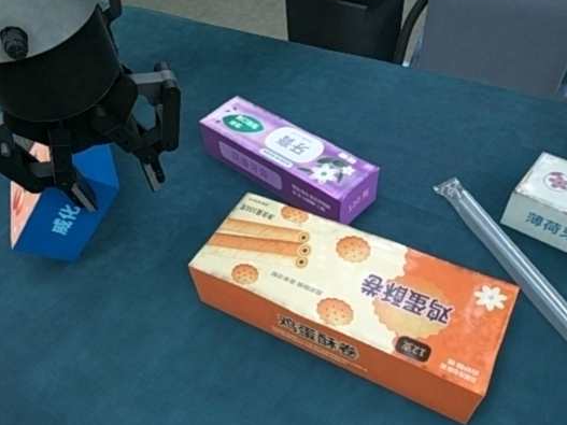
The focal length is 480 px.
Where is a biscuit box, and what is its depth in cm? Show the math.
Location: (274, 278)
Opposite edges: (218, 228), (495, 357)
Span in the image = √((495 - 218)² + (357 - 228)²) = 306 px
True span ≈ 22.2 cm
Distance from the camera = focal length × true span / span in the image = 480 × 22.2 / 306 = 34.8 cm
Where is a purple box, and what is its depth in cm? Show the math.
Location: (245, 149)
Opposite edges: (203, 119), (369, 203)
Span in the image = √((369 - 203)² + (203 - 119)²) = 186 px
True span ≈ 19.3 cm
Distance from the camera = focal length × true span / span in the image = 480 × 19.3 / 186 = 49.8 cm
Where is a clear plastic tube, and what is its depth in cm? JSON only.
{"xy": [562, 312], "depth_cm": 36.2}
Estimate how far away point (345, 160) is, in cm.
44.1
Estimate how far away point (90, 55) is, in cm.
25.3
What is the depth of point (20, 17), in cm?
20.8
